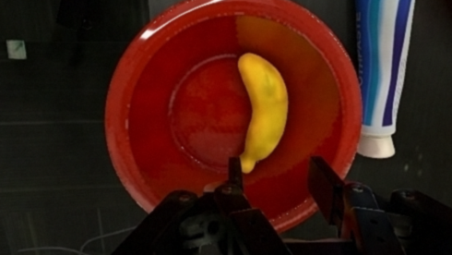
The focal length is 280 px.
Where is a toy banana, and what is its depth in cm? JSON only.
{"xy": [265, 139], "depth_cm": 22.0}
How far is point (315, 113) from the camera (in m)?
0.216
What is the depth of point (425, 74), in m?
0.243
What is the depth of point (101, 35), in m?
0.878
